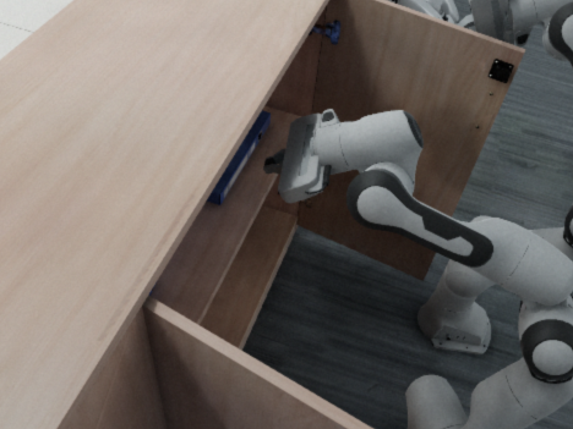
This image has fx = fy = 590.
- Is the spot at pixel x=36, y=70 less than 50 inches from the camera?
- yep
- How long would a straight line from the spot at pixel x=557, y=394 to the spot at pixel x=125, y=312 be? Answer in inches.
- 30.4 inches
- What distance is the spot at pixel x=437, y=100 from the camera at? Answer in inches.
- 53.4 inches
